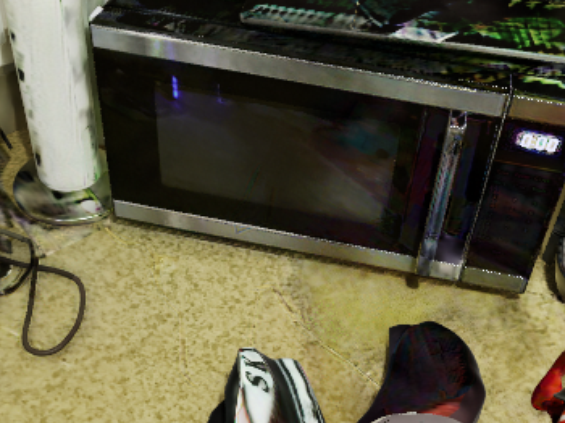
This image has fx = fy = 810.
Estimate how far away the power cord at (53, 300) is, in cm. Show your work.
Actual size ≈ 6.4 cm
Edge pixels: (29, 297), (85, 304)
Size in the image = sqrt((85 - 29)^2 + (304 - 297)^2) = 56 px
Depth = focal length * actual size / size in the image = 810 * 6.4 / 56 = 92.6 cm
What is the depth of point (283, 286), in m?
0.96
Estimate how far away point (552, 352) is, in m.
0.92
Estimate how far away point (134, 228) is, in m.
1.02
